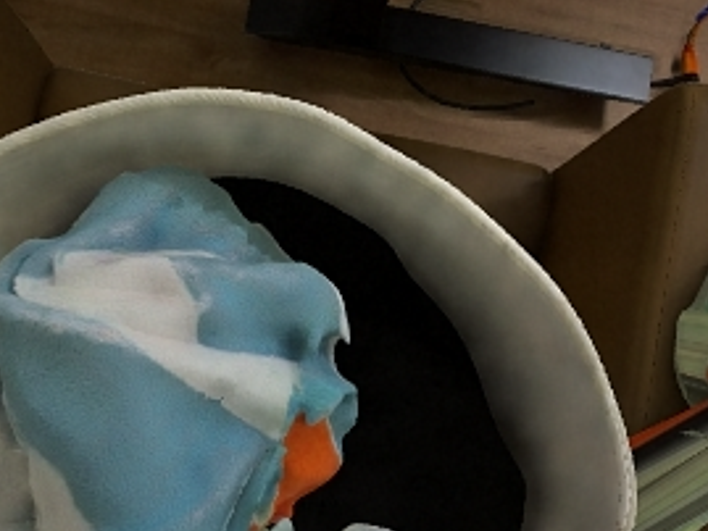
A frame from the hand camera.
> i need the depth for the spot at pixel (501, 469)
45.3cm
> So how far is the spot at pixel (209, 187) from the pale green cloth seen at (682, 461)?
33.6cm
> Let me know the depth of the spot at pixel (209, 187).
43.7cm
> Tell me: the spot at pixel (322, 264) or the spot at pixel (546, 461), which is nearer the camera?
the spot at pixel (546, 461)
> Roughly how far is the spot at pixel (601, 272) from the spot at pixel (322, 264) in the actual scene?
22.9cm
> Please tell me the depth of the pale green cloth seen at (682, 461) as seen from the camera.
45.9cm
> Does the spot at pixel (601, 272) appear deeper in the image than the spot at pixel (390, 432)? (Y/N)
Y
